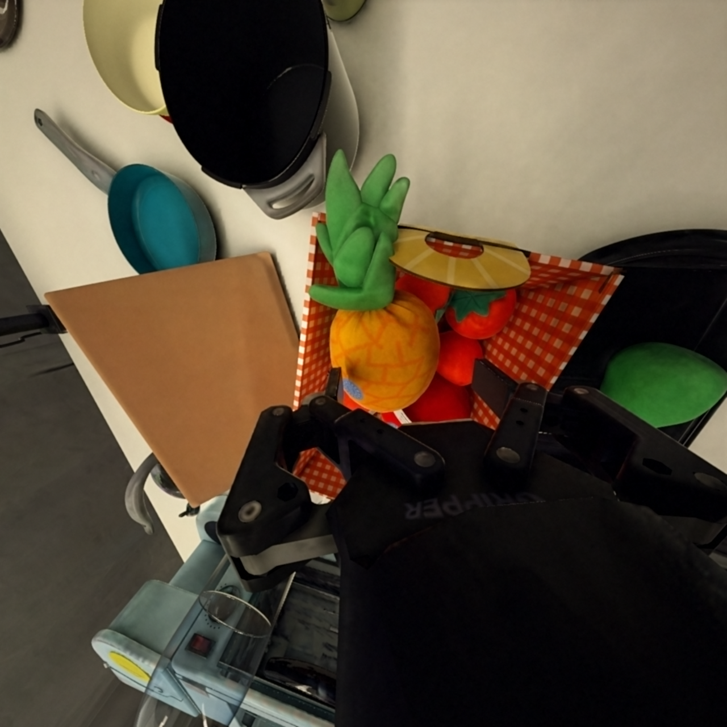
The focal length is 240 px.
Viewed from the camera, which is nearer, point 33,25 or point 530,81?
point 530,81

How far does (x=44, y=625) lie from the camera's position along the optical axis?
0.669m

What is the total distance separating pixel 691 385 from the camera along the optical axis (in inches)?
6.96

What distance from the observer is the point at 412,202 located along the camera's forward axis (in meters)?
0.221

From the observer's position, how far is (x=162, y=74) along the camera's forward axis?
152 mm

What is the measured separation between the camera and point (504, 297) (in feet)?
0.618

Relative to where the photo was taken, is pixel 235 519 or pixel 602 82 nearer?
pixel 235 519

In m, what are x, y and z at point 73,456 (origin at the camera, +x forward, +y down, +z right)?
(0.729, 0.277, -0.866)

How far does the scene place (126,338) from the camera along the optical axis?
22.2cm

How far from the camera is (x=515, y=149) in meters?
0.192

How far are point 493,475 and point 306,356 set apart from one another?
0.157 metres

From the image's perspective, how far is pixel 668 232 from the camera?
0.172m

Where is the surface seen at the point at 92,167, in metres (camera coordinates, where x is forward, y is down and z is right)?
(0.248, -0.199, -0.274)

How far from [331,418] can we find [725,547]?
0.570 metres

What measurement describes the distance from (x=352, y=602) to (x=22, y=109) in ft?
1.733

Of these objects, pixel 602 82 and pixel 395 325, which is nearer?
pixel 395 325

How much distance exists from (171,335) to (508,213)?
32.8cm

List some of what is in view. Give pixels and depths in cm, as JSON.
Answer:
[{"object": "blue frying pan", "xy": [143, 209], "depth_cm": 27.6}, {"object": "pineapple plush", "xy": [394, 372], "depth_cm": 15.3}]
